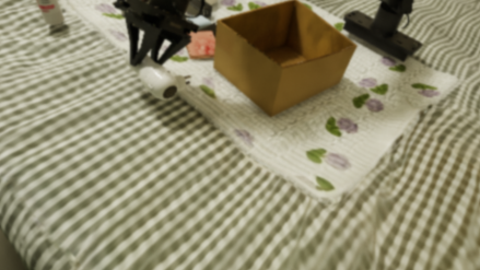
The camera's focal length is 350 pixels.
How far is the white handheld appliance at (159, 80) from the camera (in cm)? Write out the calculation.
Actual size ≈ 9.9 cm
Edges: (126, 64), (180, 90)
Apparent size = sqrt((180 - 126)^2 + (90 - 64)^2) = 60 px
Distance = focal length * actual size / apparent size = 350 * 9.9 / 60 = 57.8 cm
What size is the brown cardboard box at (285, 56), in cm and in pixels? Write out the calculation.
Actual size ≈ 23.8 cm
Edges: (236, 14), (324, 90)
Apparent size = sqrt((324 - 236)^2 + (90 - 14)^2) = 116 px
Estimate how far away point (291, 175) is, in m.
0.531
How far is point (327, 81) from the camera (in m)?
0.735
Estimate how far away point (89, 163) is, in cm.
47.9
